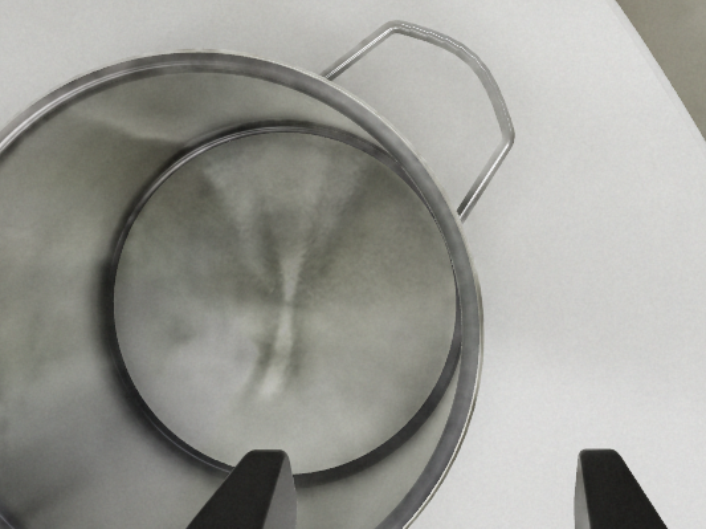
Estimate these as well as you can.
**Question:** I'd like the distance from the camera to the surface at (208, 279). Roughly is fine.
**Answer:** 22 cm

**Question:** Could you estimate how far the surface at (127, 314) is from the fingertips of the gripper? Roughly is fine.
**Answer:** 14 cm

**Question:** In which direction and by how much should the end effector translate sideways to align with the surface at (208, 279)? Roughly is fine.
**Answer:** left 6 cm

**Question:** How far must the fingertips go to be at the surface at (43, 414)? Roughly is fine.
**Answer:** 12 cm

